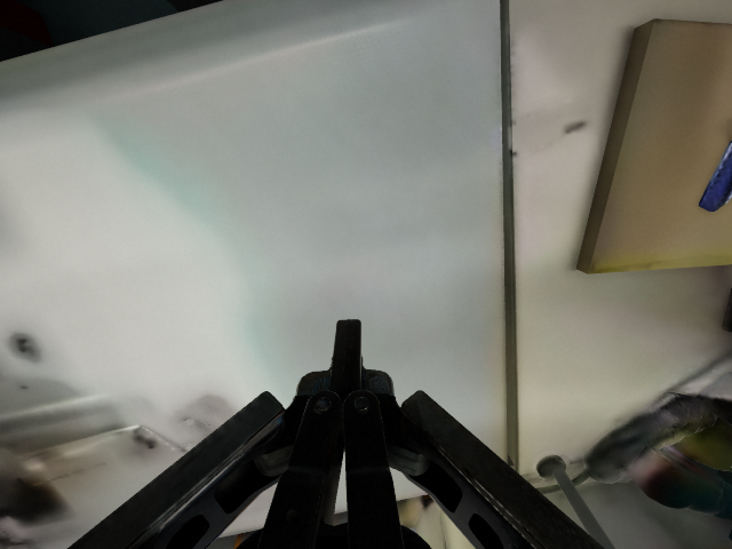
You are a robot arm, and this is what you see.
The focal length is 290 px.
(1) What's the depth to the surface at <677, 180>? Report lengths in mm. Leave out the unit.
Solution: 254
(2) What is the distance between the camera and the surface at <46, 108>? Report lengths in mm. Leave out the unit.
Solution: 221
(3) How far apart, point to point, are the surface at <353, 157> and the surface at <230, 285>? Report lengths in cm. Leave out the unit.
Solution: 17
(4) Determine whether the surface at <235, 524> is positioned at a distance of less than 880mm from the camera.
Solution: yes
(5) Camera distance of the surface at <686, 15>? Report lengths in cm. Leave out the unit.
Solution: 23
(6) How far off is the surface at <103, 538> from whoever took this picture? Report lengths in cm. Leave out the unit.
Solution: 6
